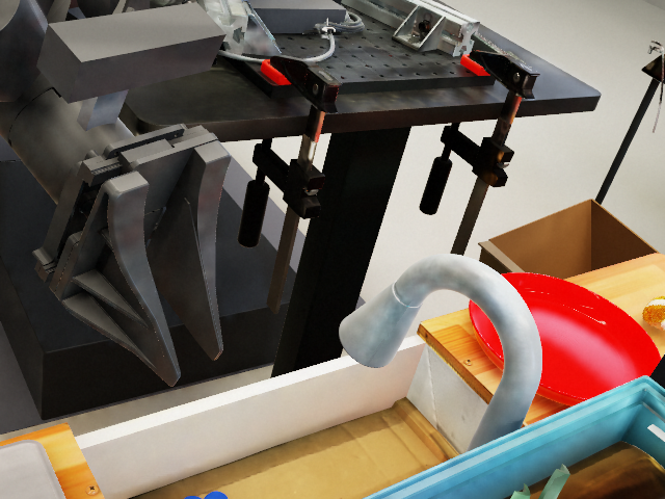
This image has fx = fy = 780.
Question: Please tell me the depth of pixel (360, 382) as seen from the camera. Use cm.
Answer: About 69.5 centimetres from the camera.

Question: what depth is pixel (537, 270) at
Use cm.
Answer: Around 132.6 centimetres.

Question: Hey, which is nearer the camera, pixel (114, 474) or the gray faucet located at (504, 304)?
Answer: The gray faucet located at (504, 304) is in front.

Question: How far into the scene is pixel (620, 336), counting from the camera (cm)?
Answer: I'd say 76.5 centimetres.

